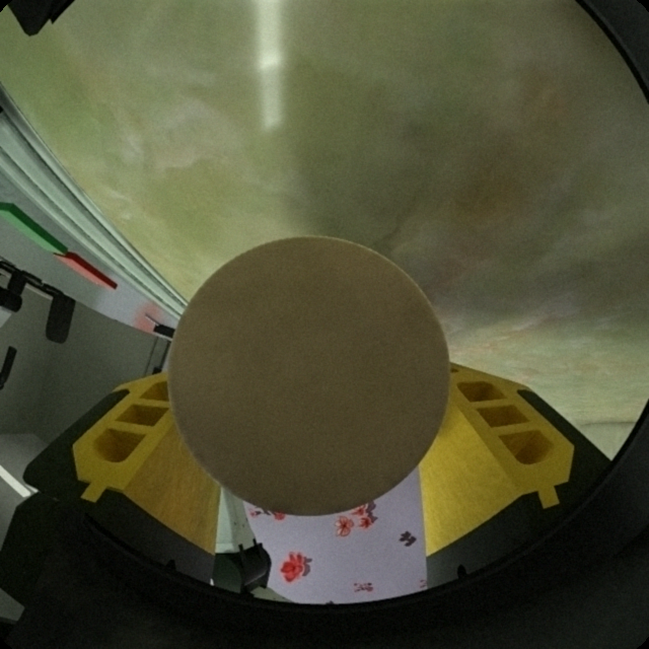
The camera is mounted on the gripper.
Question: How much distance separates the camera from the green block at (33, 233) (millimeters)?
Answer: About 134 mm.

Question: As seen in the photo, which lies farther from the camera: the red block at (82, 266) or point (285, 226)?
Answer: The red block at (82, 266).

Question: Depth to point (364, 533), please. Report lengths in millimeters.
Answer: About 761 mm.

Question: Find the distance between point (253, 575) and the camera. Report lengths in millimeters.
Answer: About 365 mm.

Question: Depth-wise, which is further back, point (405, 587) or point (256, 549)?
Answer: Point (405, 587).

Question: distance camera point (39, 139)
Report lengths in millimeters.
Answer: About 63 mm.

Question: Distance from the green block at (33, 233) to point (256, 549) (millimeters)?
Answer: About 517 mm.

